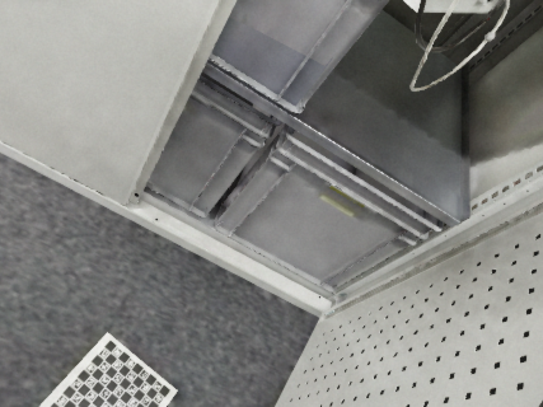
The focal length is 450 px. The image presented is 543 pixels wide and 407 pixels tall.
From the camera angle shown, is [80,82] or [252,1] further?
[80,82]

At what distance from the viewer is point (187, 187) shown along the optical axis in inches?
43.79

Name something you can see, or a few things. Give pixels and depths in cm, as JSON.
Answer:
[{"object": "grey bin", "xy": [333, 32], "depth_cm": 69.5}]

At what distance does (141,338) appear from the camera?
1.057 metres

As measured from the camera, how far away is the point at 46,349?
37.73 inches

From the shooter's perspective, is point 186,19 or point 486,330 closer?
point 486,330

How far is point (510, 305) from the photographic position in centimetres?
62.5

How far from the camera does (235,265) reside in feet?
3.991

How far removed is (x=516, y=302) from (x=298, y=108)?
1.548ft

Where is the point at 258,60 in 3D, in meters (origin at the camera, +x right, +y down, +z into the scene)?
(-0.022, -0.246, 0.771)

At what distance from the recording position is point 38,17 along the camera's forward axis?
2.516 ft

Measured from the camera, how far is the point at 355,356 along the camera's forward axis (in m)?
0.911

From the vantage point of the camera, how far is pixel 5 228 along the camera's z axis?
1035mm

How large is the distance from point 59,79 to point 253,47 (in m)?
0.394

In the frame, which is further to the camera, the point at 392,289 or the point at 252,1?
the point at 392,289

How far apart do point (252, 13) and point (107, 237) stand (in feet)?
2.267

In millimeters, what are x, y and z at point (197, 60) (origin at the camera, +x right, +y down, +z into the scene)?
(-126, -244, 766)

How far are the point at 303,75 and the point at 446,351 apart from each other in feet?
1.643
